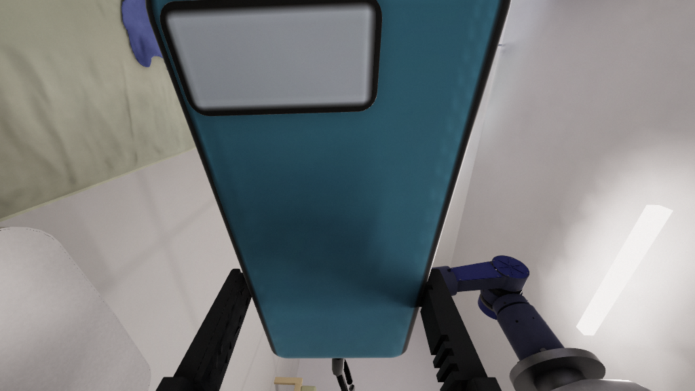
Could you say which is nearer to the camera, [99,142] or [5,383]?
[99,142]

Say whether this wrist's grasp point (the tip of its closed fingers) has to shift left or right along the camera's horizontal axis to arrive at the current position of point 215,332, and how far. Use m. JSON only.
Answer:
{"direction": "left", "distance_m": 0.038}

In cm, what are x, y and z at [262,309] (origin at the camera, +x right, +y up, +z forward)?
(-3.6, -4.8, 10.1)

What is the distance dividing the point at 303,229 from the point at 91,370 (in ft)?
2.598

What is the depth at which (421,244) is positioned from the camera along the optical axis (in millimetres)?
78

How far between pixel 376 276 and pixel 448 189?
0.042m

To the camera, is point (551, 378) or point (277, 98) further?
point (551, 378)

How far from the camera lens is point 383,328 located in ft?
0.353

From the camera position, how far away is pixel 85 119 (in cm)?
33.9

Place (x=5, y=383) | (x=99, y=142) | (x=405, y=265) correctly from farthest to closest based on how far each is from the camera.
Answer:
(x=5, y=383) > (x=99, y=142) > (x=405, y=265)

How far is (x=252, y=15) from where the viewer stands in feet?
0.144

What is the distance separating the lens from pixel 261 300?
0.097 metres

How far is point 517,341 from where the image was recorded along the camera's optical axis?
530 mm

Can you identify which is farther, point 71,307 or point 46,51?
point 71,307

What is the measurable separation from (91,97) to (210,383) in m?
0.474

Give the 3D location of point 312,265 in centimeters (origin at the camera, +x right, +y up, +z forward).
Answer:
(-1.2, -2.5, 8.4)

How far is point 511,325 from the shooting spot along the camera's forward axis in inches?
21.85

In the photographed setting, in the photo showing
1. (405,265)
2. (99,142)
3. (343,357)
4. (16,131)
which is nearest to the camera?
(405,265)

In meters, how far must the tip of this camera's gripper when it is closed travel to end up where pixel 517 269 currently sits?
0.693

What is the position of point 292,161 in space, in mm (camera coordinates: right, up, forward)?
(-14, 9, 61)

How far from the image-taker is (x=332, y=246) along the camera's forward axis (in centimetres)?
7.9

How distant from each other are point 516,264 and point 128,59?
940mm

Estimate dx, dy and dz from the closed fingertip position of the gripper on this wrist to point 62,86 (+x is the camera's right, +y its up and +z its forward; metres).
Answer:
(-0.368, 0.179, 0.211)

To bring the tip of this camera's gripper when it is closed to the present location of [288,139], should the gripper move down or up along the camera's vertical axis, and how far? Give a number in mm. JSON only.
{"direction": "up", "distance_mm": 50}

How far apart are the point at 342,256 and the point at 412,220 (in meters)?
0.027

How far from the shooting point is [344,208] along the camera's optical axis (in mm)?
70

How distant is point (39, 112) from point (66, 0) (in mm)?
158
